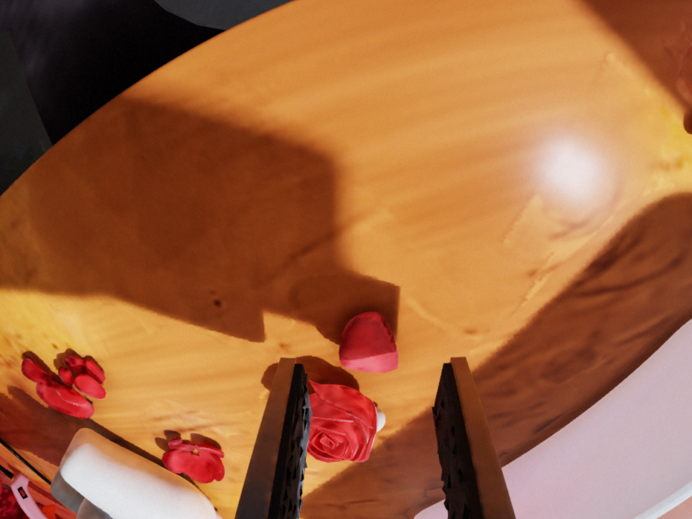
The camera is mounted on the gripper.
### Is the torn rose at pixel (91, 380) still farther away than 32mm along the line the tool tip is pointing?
nope

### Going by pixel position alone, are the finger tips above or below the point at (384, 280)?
below

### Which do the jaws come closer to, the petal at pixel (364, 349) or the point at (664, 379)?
the petal at pixel (364, 349)

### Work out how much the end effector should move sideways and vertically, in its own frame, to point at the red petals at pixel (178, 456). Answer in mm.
103mm to the left, then 93mm down

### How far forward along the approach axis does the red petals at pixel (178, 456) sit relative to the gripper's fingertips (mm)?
about 18mm

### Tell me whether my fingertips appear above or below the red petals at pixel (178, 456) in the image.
above

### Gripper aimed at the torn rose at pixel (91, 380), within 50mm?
nope

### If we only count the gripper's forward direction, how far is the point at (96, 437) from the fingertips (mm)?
about 13mm

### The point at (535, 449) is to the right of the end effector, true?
yep

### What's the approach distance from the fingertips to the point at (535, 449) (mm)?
about 21mm

